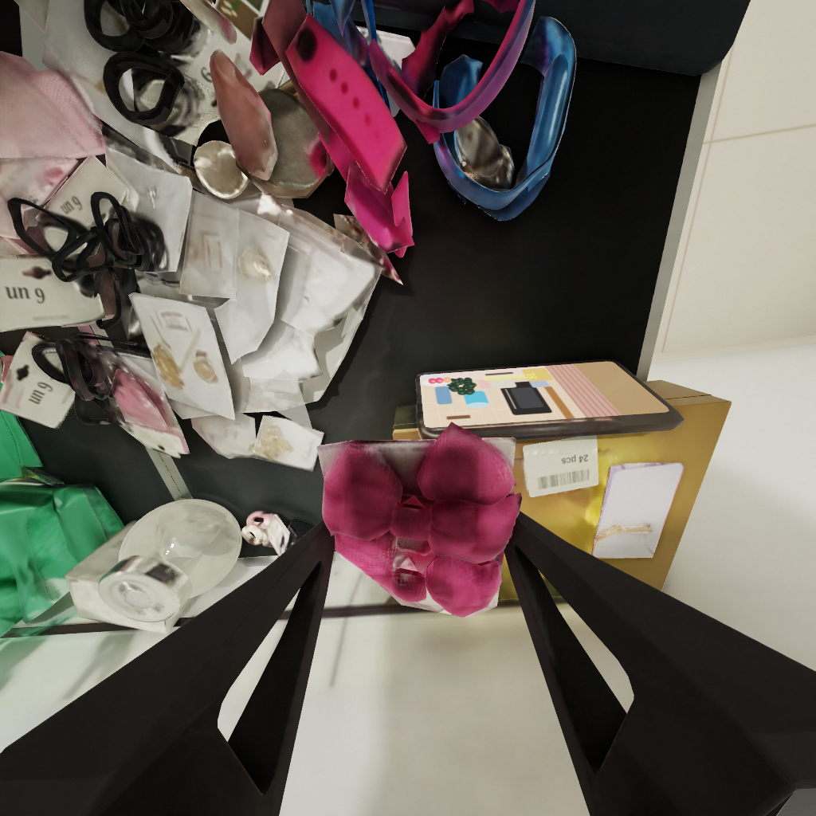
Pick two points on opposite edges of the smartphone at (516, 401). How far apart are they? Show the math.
Actual size ≈ 16.1 cm
Endpoints: (416, 408), (657, 393)
Apparent size = sqrt((657 - 416)^2 + (408 - 393)^2) = 241 px
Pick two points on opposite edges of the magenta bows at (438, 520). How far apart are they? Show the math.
Actual size ≈ 6.7 cm
Endpoints: (329, 530), (518, 514)
Apparent size = sqrt((518 - 329)^2 + (530 - 514)^2) = 190 px
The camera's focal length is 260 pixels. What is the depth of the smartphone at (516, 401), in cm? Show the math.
Distance = focal length * actual size / apparent size = 260 * 16.1 / 241 = 17.4 cm
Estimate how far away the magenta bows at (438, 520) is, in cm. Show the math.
Distance = focal length * actual size / apparent size = 260 * 6.7 / 190 = 9.2 cm
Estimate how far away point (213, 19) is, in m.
0.093
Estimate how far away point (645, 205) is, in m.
0.173
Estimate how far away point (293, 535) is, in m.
0.267
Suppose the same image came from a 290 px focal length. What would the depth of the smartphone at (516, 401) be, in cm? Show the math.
Distance = focal length * actual size / apparent size = 290 * 16.1 / 241 = 19.4 cm
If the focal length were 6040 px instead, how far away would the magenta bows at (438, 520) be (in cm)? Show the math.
Distance = focal length * actual size / apparent size = 6040 * 6.7 / 190 = 213.0 cm
